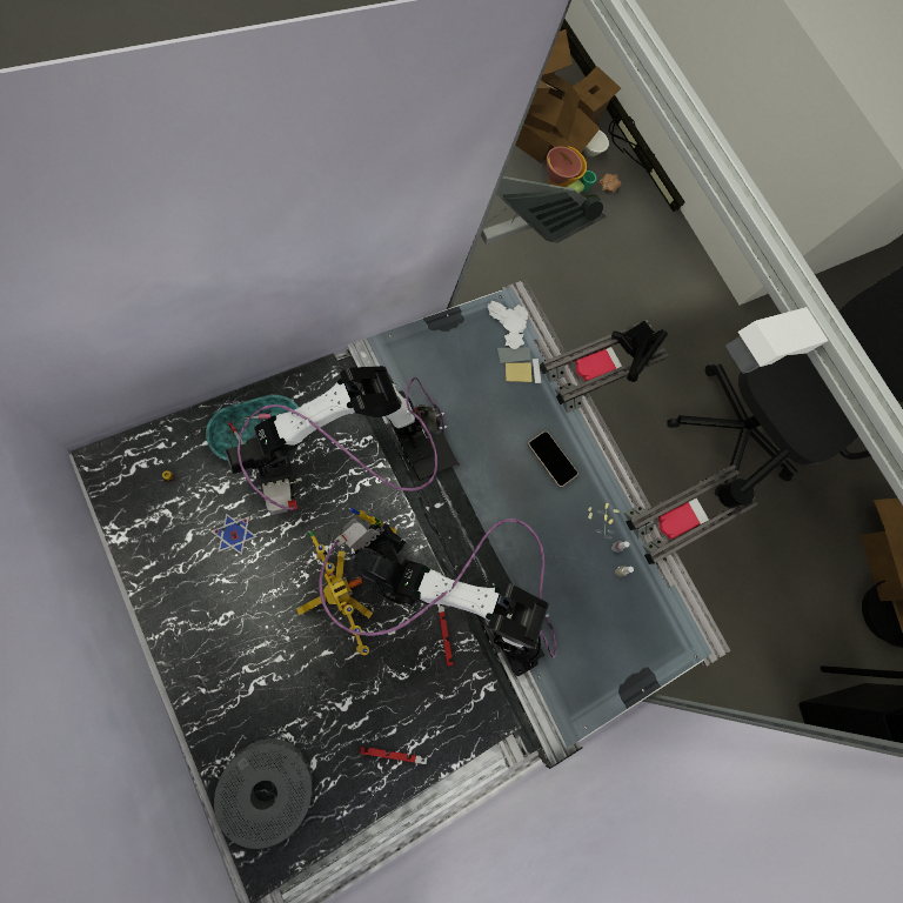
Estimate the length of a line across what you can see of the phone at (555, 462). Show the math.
Actual span ≈ 16.0 cm
Endpoints: (536, 436), (569, 482)
Apparent span = sqrt((569 - 536)^2 + (482 - 436)^2) = 57 px
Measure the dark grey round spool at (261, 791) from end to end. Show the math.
Actual span ≈ 20.0 cm
Endpoints: (222, 772), (305, 814)
Apparent span = sqrt((305 - 222)^2 + (814 - 772)^2) = 93 px
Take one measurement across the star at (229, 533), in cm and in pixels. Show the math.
Actual span ≈ 10.9 cm
Endpoints: (211, 532), (257, 536)
Apparent span = sqrt((257 - 211)^2 + (536 - 532)^2) = 46 px
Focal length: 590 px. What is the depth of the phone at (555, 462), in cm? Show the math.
Distance from the camera = focal length * actual span / apparent span = 590 * 16.0 / 57 = 165.6 cm
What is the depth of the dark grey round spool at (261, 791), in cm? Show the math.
Distance from the camera = focal length * actual span / apparent span = 590 * 20.0 / 93 = 126.9 cm
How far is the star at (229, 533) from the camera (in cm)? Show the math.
Distance from the camera = focal length * actual span / apparent span = 590 * 10.9 / 46 = 139.8 cm
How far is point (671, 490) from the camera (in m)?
2.62
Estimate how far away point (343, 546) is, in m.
1.52
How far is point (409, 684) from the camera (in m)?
1.46
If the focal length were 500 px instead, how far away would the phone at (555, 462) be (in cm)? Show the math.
Distance from the camera = focal length * actual span / apparent span = 500 * 16.0 / 57 = 140.4 cm
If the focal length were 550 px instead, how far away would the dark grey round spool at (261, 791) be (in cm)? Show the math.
Distance from the camera = focal length * actual span / apparent span = 550 * 20.0 / 93 = 118.3 cm
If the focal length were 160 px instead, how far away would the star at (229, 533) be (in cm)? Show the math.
Distance from the camera = focal length * actual span / apparent span = 160 * 10.9 / 46 = 37.9 cm
